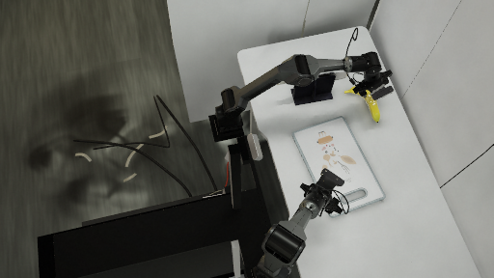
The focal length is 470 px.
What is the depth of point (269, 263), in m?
1.20
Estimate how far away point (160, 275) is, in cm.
189.6
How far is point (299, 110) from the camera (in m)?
1.89
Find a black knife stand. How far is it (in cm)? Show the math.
Location: (315, 88)
Opposite edges: (291, 94), (332, 87)
Apparent size = √((332 - 291)² + (94 - 87)²) = 42 px
True size ≈ 16.8 cm
Distance = focal length × true size / apparent size = 470 × 16.8 / 42 = 188.0 cm
